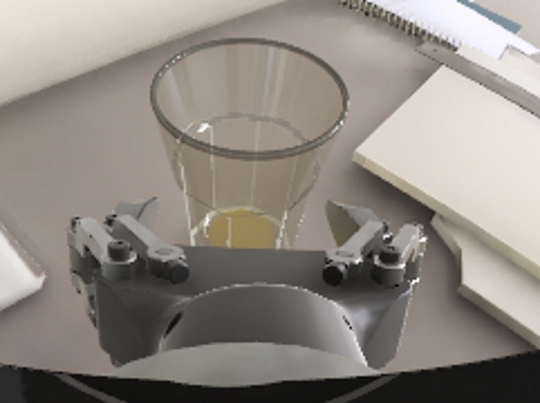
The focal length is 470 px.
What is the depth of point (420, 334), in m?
0.241
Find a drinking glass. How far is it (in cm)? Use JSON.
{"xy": [258, 108], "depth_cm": 25.2}
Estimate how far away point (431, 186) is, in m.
0.295
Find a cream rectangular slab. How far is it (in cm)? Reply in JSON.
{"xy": [424, 142], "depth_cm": 32.8}
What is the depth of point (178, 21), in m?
0.400
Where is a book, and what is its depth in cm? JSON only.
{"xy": [370, 10], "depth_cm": 50.6}
